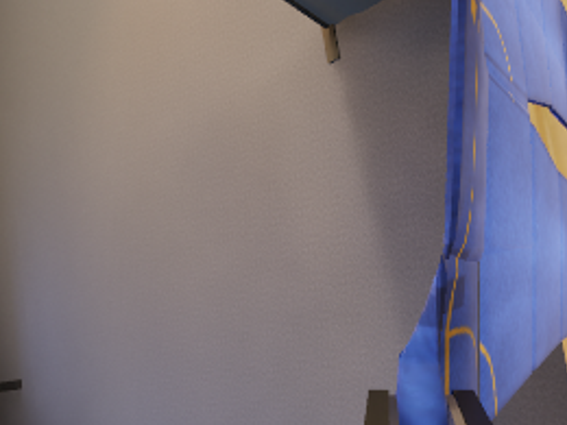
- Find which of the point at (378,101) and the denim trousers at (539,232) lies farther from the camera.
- I'd go with the point at (378,101).
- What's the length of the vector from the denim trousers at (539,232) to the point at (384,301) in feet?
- approx 4.5 feet
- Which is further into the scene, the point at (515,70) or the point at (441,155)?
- My answer is the point at (441,155).
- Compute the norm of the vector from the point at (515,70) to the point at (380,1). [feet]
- Approximately 5.3 feet.
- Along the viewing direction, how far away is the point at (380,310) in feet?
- The camera is 5.2 feet from the point at (380,310).
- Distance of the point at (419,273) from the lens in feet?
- That's 4.8 feet.
